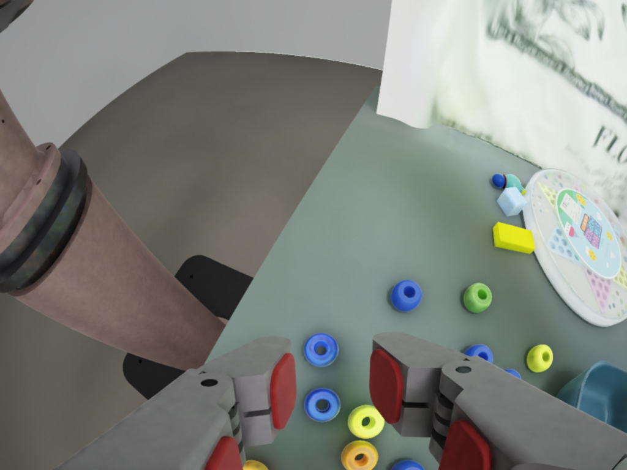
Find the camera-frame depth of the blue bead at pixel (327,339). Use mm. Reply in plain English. The distance between the lens and the blue bead at pixel (327,339) is 209 millimetres.
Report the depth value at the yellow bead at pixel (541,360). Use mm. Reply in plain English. From where the picture was taken, the yellow bead at pixel (541,360) is about 181 millimetres away.
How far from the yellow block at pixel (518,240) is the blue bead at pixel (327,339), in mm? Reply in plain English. The actual distance between the blue bead at pixel (327,339) and the yellow block at pixel (518,240) is close to 254 millimetres.
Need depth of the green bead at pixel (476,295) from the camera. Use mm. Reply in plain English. The green bead at pixel (476,295) is at a depth of 225 millimetres.
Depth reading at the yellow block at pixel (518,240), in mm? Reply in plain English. The camera sees the yellow block at pixel (518,240) at a depth of 266 millimetres.
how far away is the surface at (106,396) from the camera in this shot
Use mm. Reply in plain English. Relative to the camera, the surface at (106,396) sits at a depth of 750 millimetres.
